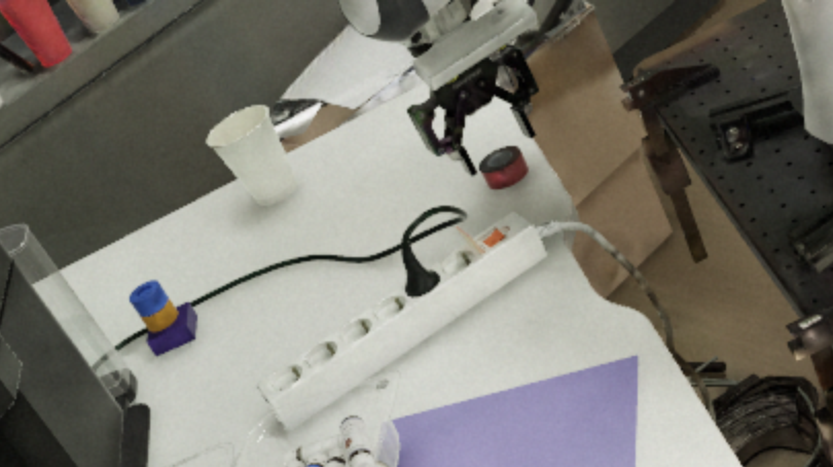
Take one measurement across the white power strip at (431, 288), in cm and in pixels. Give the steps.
Actual span: about 32.1 cm
Endpoints: (267, 401), (529, 222)
Span in the image = sqrt((529 - 267)^2 + (401 - 222)^2) = 317 px
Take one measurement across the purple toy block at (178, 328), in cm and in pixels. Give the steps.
Actual span: about 6.7 cm
Endpoints: (154, 351), (196, 312)
Span in the image = sqrt((196 - 154)^2 + (351 - 312)^2) = 57 px
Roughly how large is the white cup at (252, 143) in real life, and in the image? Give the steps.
Actual span: about 13.0 cm
Endpoints: (228, 115), (293, 191)
Span in the image = sqrt((293 - 228)^2 + (191 - 115)^2) = 100 px
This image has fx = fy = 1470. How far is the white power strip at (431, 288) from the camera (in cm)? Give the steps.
Depth = focal length * actual span / span in the image = 1470 * 32.1 / 317 = 148.9 cm
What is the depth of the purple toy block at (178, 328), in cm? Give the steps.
Depth = focal length * actual span / span in the image = 1470 * 6.7 / 57 = 172.8 cm
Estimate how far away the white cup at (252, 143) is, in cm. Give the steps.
Depth = focal length * actual span / span in the image = 1470 * 13.0 / 100 = 191.1 cm
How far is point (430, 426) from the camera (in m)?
1.366
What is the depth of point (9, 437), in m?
1.356
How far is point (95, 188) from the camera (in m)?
2.662
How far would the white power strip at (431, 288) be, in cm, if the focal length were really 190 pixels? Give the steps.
Depth = focal length * actual span / span in the image = 190 * 32.1 / 317 = 19.2 cm
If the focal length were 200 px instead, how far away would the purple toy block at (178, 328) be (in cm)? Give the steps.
Depth = focal length * actual span / span in the image = 200 * 6.7 / 57 = 23.5 cm
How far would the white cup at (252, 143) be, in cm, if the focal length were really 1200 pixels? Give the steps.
Depth = focal length * actual span / span in the image = 1200 * 13.0 / 100 = 156.0 cm
